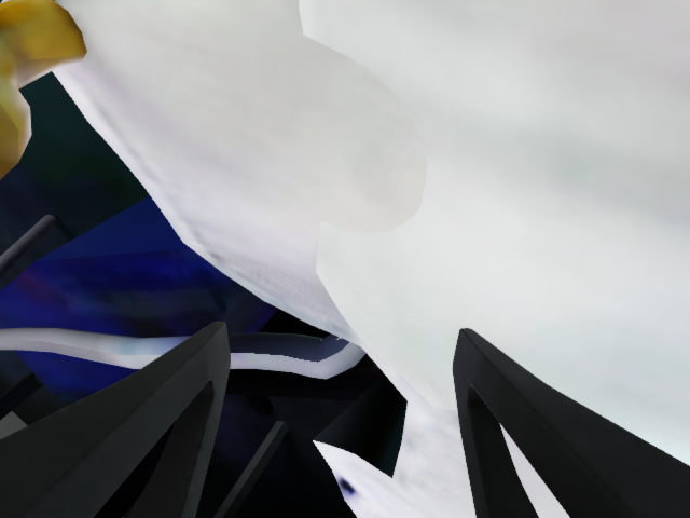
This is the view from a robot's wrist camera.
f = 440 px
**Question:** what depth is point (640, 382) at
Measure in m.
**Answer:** approximately 0.142 m

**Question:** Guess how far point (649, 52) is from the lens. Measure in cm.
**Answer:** approximately 9.5 cm

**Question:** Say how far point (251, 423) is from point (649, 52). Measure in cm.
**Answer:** approximately 193.7 cm

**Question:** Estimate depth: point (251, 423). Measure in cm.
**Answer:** approximately 183.4 cm

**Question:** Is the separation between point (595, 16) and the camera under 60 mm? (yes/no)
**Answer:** no

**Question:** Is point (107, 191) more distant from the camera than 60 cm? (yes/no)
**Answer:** yes

